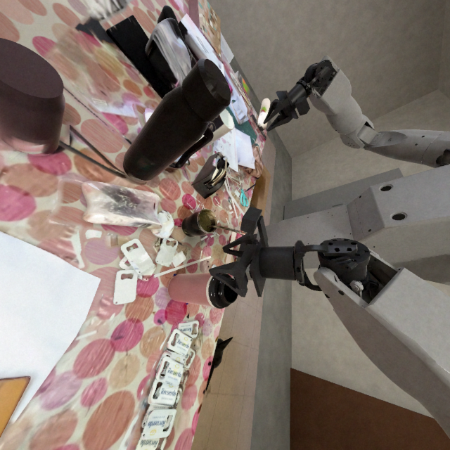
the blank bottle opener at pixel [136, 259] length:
3.3 inches
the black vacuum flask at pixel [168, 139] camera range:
12.5 inches
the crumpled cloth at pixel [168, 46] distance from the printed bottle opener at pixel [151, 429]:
43.4 inches
